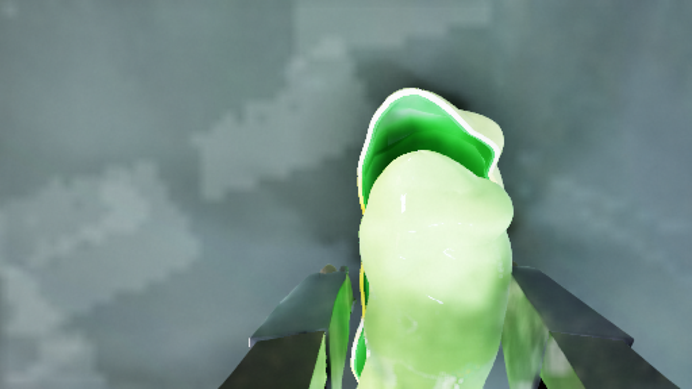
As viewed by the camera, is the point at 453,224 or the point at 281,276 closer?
the point at 453,224

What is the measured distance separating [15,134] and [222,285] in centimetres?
5.3

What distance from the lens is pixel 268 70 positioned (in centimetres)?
14.5

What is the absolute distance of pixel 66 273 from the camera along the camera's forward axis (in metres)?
0.177

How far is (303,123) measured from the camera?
152 mm

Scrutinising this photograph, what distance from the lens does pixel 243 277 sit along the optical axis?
0.178 m

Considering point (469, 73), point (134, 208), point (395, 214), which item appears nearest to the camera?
point (395, 214)

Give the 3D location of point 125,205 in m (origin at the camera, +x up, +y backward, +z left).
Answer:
(-0.002, -0.165, 0.044)

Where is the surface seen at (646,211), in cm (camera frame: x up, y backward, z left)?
(-0.3, -16.5, -6.0)

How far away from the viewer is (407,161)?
124 mm

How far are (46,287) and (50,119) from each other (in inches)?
1.79

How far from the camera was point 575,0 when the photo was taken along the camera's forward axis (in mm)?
136

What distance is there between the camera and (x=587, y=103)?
149 mm

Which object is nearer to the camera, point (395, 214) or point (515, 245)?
point (395, 214)

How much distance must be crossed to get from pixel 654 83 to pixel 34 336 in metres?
0.144

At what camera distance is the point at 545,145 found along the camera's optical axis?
0.508 ft

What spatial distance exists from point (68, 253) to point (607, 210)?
111mm

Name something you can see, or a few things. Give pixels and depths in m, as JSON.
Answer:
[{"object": "green vegetable", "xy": [407, 288], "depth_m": 0.130}]
